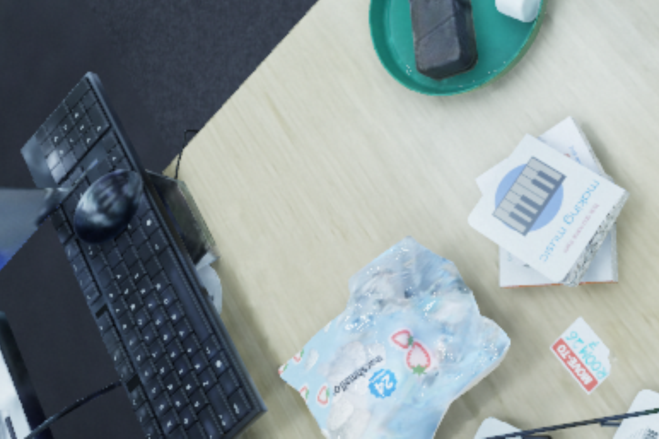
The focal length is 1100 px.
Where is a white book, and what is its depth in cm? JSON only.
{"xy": [555, 234], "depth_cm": 86.6}
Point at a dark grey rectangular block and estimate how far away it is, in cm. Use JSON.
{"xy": [448, 24], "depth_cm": 98.6}
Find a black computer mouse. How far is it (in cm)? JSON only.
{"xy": [91, 216], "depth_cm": 110.1}
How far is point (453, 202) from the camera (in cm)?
98.7
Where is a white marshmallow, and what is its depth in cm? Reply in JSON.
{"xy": [523, 4], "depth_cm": 95.0}
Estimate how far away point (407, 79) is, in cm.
102.7
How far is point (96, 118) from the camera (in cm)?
117.1
